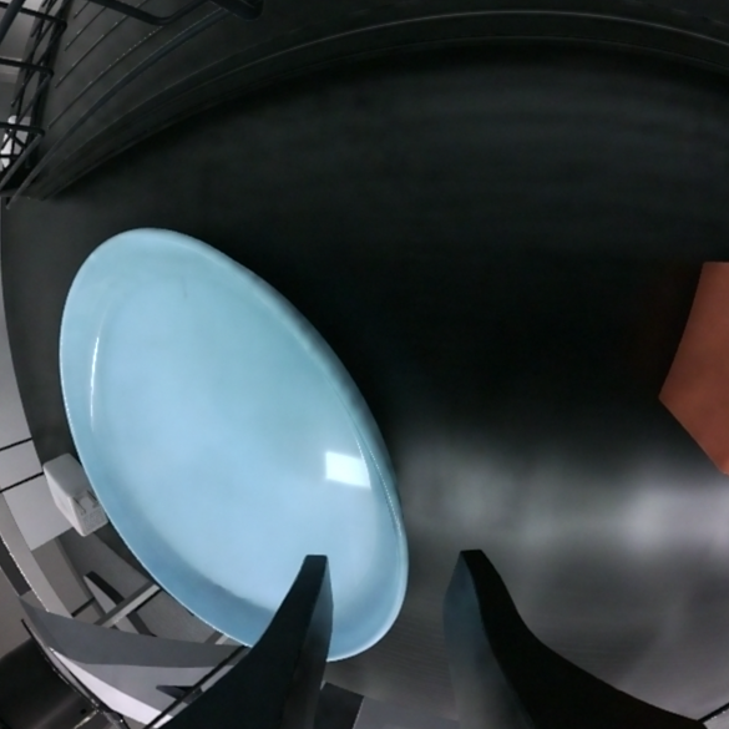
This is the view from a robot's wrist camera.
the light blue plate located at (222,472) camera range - 5.0 inches.
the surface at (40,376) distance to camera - 8.5 inches.
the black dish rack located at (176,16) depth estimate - 2.1 inches.
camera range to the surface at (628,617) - 3.2 inches.
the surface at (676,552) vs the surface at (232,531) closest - The surface at (676,552).
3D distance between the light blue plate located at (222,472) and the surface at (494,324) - 4.2 inches.
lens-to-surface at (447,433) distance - 3.6 inches.
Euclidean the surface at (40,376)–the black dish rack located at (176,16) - 11.4 inches.
